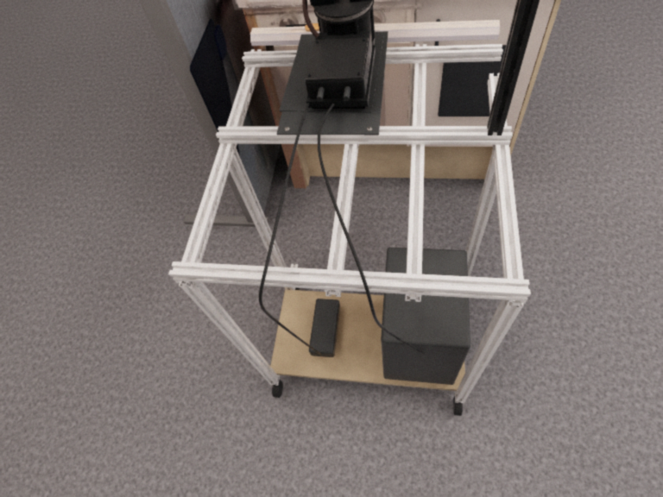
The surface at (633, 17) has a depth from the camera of 1.7 m.
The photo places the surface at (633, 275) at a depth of 1.2 m.
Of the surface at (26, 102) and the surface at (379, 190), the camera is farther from the surface at (26, 102).
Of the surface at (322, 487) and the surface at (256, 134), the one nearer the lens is the surface at (256, 134).
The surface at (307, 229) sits 1.4 m from the camera.
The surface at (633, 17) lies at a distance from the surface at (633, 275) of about 1.2 m.
